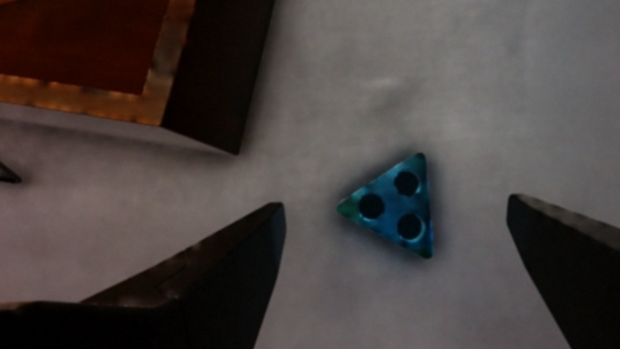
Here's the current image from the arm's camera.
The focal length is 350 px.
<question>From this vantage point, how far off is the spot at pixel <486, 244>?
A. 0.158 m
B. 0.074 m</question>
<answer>A</answer>
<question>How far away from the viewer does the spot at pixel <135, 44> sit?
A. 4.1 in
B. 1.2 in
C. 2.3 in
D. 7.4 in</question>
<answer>D</answer>
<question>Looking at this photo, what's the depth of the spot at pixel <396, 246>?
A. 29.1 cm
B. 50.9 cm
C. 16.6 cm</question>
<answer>C</answer>
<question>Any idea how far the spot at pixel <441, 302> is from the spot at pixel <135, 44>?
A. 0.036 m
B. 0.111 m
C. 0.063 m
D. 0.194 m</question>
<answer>D</answer>
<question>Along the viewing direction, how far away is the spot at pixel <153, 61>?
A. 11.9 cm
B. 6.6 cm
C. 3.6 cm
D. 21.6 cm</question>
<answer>A</answer>
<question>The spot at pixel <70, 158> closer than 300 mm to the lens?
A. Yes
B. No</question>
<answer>A</answer>
